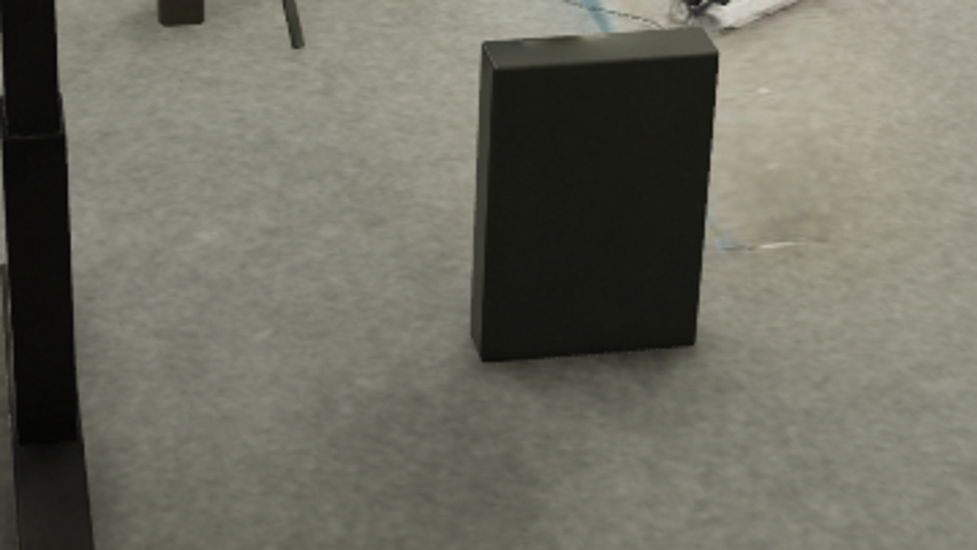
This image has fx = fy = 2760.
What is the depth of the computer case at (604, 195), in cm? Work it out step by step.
True span: about 23.6 cm
Endpoints: (476, 190), (707, 199)
Span in pixels = sqrt((707 - 476)^2 + (199 - 190)^2) = 231 px
Distance = focal length * true span / span in pixels = 2760 * 23.6 / 231 = 282.0 cm
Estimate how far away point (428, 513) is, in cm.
265.7
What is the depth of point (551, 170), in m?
2.77
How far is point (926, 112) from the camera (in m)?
3.32
